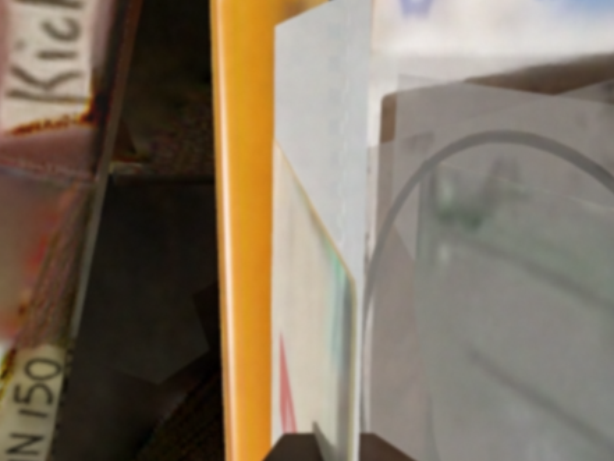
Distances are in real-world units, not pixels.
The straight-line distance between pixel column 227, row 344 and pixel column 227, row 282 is 2 centimeters.
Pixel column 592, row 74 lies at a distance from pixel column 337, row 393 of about 11 centimeters.
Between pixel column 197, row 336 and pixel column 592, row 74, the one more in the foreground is pixel column 592, row 74.
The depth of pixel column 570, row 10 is 18 centimeters.
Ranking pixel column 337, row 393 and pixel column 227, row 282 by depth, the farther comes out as pixel column 227, row 282.
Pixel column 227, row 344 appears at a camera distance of 24 centimeters.
